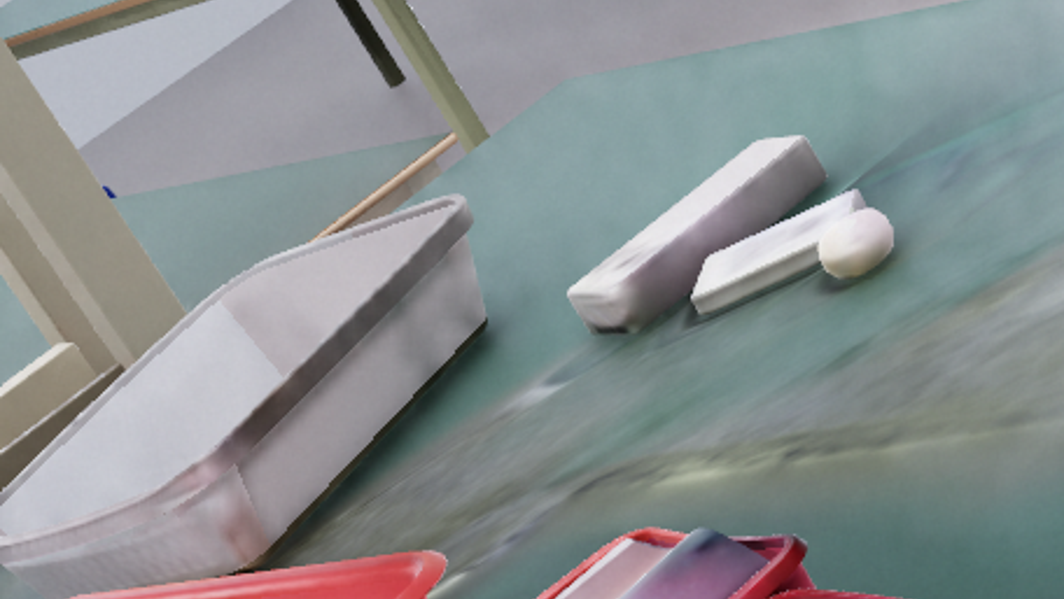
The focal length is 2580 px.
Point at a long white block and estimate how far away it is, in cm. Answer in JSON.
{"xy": [752, 192], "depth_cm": 161.9}
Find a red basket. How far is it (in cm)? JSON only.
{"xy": [785, 546], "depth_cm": 101.7}
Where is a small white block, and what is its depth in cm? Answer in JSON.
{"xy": [750, 269], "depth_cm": 153.0}
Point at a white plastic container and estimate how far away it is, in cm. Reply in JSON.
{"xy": [285, 339], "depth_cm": 186.8}
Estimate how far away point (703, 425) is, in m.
1.385
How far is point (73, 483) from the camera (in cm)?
171.7
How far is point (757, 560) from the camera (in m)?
1.032
